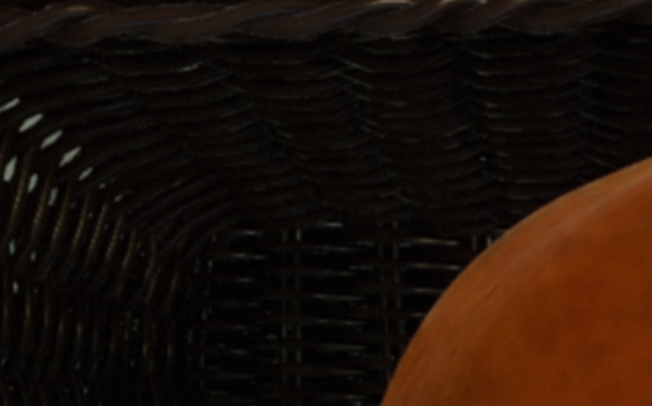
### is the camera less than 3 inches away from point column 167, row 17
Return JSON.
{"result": false}

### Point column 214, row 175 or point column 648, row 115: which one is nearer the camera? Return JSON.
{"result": "point column 648, row 115"}

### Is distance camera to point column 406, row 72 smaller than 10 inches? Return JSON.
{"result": true}

